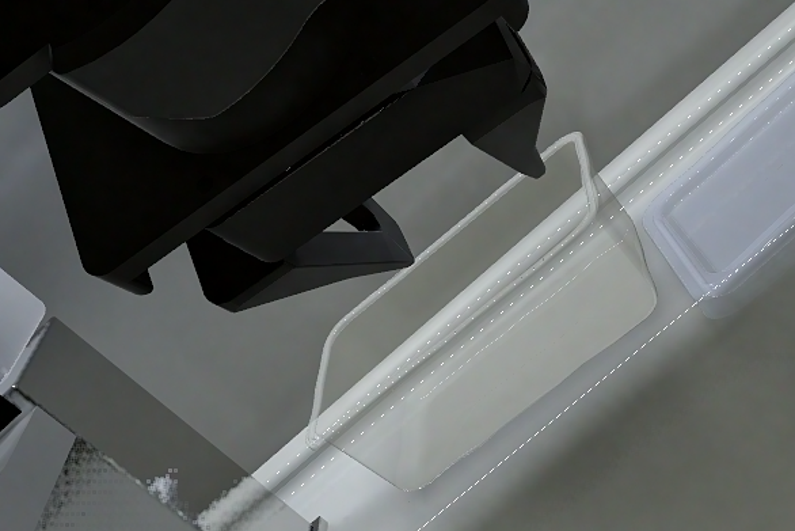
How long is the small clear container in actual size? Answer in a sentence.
The true length of the small clear container, not its pixel size, is 12.9 centimeters.

